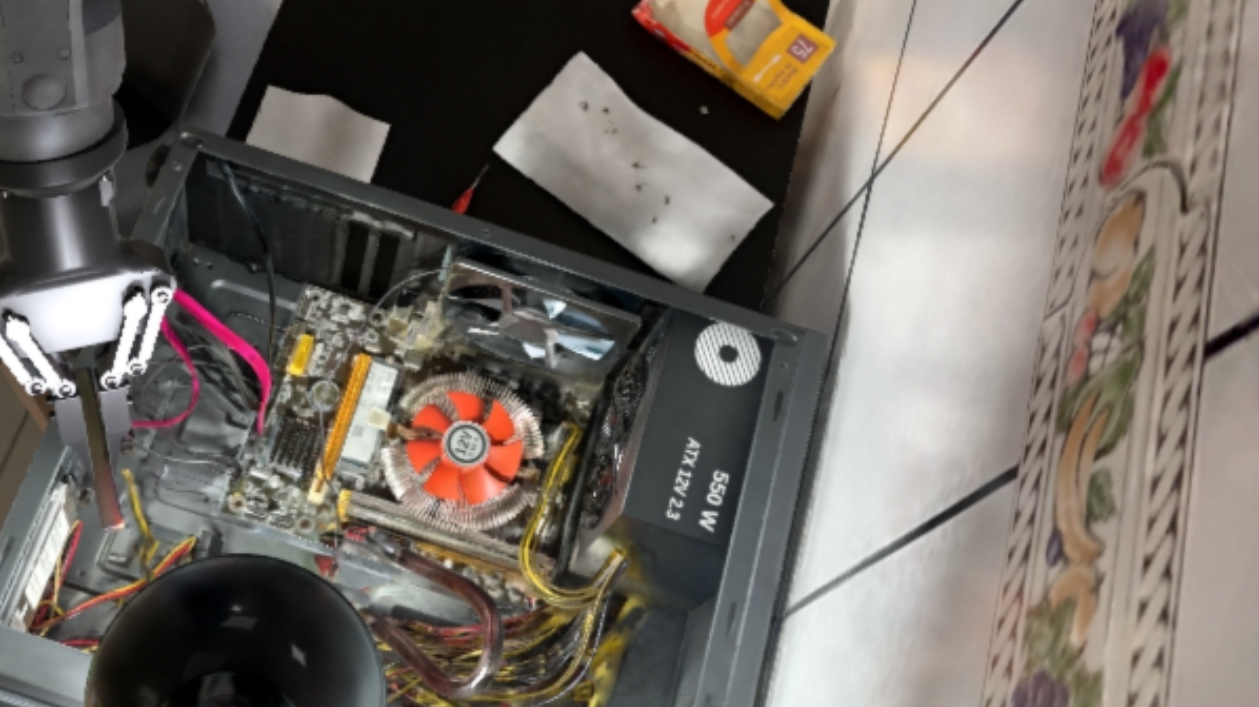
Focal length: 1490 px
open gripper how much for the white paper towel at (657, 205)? 9.7 cm, roughly.
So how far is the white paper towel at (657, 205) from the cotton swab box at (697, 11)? Best guess: 20.0 cm.
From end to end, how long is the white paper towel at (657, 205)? around 19.1 cm
